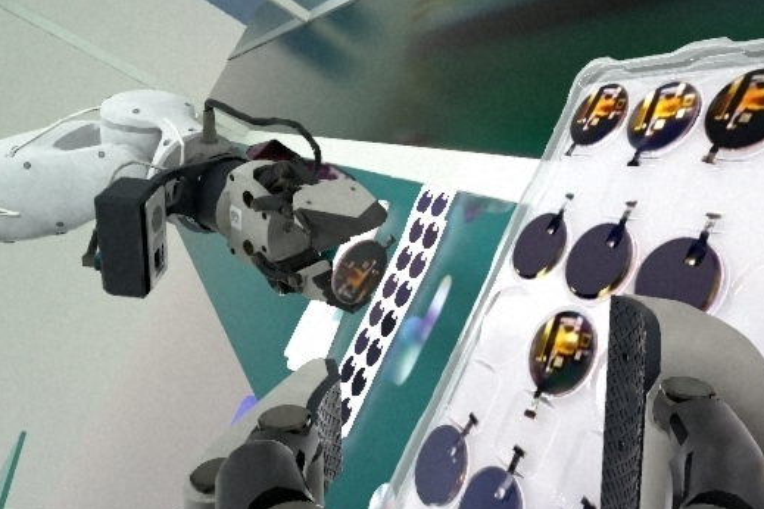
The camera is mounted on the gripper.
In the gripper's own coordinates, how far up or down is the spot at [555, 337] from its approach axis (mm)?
Down: 56 mm.

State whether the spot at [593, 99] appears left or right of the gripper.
Right.

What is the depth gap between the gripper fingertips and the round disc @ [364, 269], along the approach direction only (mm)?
245 mm.

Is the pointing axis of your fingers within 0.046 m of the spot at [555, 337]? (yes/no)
No.

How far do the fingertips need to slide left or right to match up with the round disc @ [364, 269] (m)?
Left: 0.058 m.

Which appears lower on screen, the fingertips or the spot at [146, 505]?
The spot at [146, 505].

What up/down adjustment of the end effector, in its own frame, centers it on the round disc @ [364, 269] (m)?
Down: 0.040 m.

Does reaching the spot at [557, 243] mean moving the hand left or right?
Right.

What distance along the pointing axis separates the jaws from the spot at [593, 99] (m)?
0.257 m.

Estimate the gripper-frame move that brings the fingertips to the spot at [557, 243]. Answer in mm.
Right: 60 mm / down: 13 mm / forward: 204 mm.

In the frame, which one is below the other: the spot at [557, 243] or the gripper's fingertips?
The gripper's fingertips.

